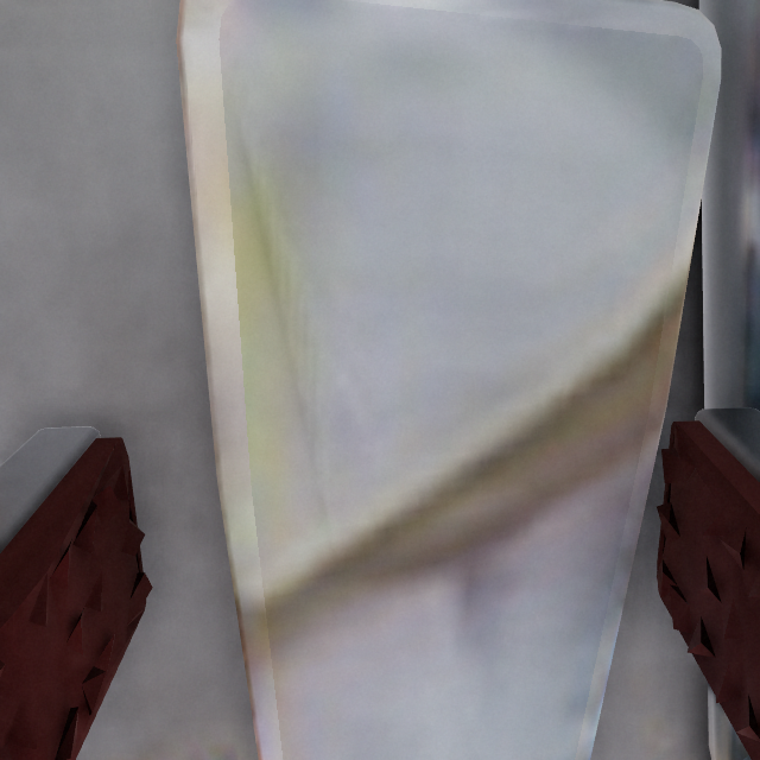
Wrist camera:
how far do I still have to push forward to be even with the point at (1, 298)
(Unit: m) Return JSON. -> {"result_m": 0.020}
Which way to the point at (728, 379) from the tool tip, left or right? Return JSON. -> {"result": "right"}
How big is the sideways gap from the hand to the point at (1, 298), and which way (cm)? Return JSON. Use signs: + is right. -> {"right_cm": -4.1}
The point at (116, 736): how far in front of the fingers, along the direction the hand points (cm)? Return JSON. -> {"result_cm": 1.7}
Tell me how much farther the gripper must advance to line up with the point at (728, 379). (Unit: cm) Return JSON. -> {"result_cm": 1.1}
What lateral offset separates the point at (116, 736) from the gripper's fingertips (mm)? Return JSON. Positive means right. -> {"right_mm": -34}
